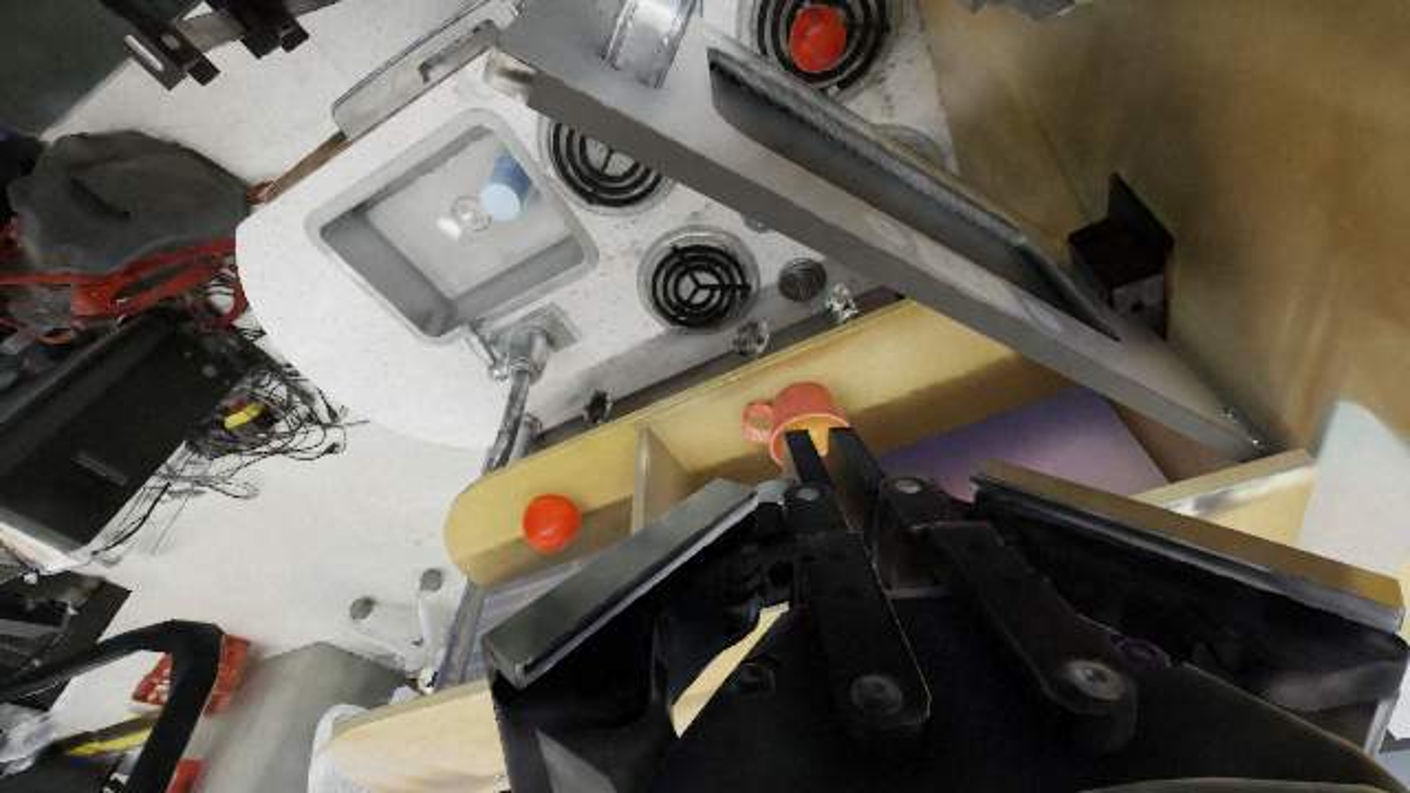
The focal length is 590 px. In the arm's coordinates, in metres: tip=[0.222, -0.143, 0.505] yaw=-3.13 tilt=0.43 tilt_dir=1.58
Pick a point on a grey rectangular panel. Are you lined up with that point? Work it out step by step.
Grey rectangular panel: pixel (968, 269)
Going straight down, the gripper lands at: (727, 55)
Gap right in the image ≈ 0.060 m
Gap up in the image ≈ 0.021 m, ignoring height (the point only appears below the landing spot because of the viewpoint)
Image right, in the arm's axes = (cos(yaw), sin(yaw)) = (cos(-3.13), sin(-3.13)) = (-1.000, -0.012)
Image up, in the arm's axes = (-sin(yaw), cos(yaw)) = (0.012, -1.000)
Move = gap right × image right + gap up × image up = 0.060 × (-1.000, -0.012) + 0.021 × (0.012, -1.000) = (-0.060, -0.022) m
Target = tip + move = (0.222, -0.143) + (-0.060, -0.022) = (0.162, -0.165) m
Distance to move = √((-0.060)² + (-0.022)²) = 0.064 m
Lined up (within 0.02 m)? 0.064 ≥ 0.02, so no
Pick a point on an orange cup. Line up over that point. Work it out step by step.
Orange cup: pixel (792, 406)
Going straight down, the gripper lands at: (727, 55)
Gap right in the image ≈ 0.025 m
Gap up in the image ≈ -0.150 m
Image right, in the arm's axes = (cos(yaw), sin(yaw)) = (cos(-3.13), sin(-3.13)) = (-1.000, -0.012)
Image up, in the arm's axes = (-sin(yaw), cos(yaw)) = (0.012, -1.000)
Move = gap right × image right + gap up × image up = 0.025 × (-1.000, -0.012) + (-0.150) × (0.012, -1.000) = (-0.027, 0.150) m
Target = tip + move = (0.222, -0.143) + (-0.027, 0.150) = (0.195, 0.007) m
Distance to move = √((-0.027)² + 0.150²) = 0.152 m
Lined up to begin with (within 0.02 m)? 0.152 ≥ 0.02, so no
